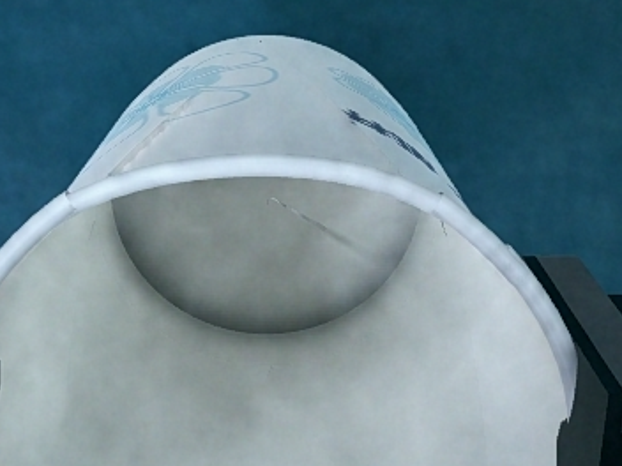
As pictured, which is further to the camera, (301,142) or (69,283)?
(69,283)

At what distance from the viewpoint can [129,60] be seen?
9.07 inches

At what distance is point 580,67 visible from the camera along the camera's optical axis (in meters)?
0.22

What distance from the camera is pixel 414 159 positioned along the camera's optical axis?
4.93 inches

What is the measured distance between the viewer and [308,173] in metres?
0.10

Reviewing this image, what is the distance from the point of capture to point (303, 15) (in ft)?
0.73

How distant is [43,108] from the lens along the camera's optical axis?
0.24m

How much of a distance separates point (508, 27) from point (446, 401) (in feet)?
0.30

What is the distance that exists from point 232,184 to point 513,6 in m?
0.07

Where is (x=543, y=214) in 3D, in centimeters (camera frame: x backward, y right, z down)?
(-22.7, 4.7, -0.4)

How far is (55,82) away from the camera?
0.23 meters

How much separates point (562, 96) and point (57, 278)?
0.11m

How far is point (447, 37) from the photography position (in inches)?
8.58

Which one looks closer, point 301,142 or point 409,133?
point 301,142

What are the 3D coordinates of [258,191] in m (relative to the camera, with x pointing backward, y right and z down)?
(-0.185, -0.009, -0.007)

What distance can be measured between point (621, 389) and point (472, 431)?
4.3 cm

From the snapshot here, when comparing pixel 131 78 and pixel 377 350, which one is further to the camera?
pixel 131 78
